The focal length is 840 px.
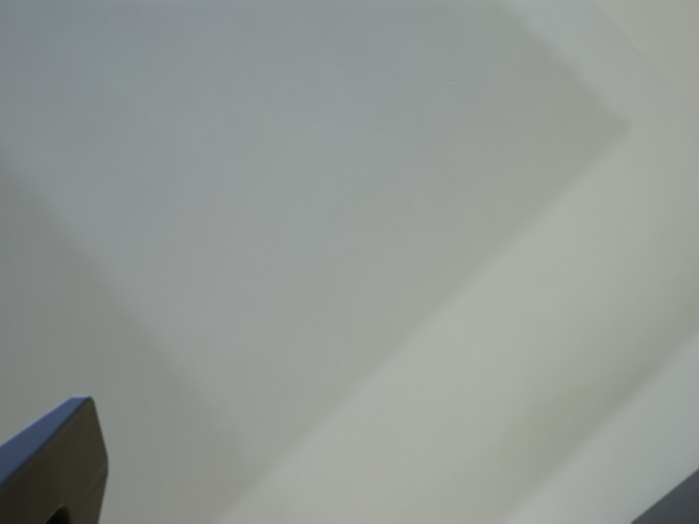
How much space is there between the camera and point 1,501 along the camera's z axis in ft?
0.297

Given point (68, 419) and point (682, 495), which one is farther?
point (682, 495)

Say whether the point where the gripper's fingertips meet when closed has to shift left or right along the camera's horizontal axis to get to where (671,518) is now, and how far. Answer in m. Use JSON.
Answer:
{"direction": "right", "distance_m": 0.337}

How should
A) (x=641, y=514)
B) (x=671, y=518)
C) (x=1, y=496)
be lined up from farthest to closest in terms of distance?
(x=641, y=514) → (x=671, y=518) → (x=1, y=496)

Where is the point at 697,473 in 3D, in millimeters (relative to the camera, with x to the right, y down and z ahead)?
(411, 250, 981)

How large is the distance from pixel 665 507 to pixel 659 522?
35mm

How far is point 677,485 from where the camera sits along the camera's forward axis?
992mm

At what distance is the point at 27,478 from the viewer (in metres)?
0.096

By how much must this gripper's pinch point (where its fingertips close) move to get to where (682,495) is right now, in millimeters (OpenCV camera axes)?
(366, 243, 829)

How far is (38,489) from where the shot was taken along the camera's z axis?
0.099 m

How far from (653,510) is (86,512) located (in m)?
0.981

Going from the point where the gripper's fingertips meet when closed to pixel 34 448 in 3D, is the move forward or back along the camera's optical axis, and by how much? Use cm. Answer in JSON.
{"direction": "back", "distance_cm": 2.0}

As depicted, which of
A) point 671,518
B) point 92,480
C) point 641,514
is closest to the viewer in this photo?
point 92,480

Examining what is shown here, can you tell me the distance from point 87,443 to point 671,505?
95.6 centimetres

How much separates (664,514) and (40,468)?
3.139 ft

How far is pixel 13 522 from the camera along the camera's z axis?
93 mm

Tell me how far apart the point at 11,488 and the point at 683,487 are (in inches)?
39.64

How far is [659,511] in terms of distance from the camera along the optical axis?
95.7 cm

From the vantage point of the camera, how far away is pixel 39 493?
0.326ft

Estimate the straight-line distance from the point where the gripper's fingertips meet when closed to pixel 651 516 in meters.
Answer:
0.947

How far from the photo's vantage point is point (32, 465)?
0.097 m

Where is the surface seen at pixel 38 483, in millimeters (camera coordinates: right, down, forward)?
(-36, 26, 99)

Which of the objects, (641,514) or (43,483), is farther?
(641,514)

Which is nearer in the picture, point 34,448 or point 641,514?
point 34,448

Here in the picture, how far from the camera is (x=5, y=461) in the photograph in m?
0.096

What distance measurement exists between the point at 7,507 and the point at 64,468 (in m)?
0.015

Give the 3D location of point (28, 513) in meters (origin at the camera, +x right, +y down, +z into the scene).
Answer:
(-0.036, 0.029, 0.097)
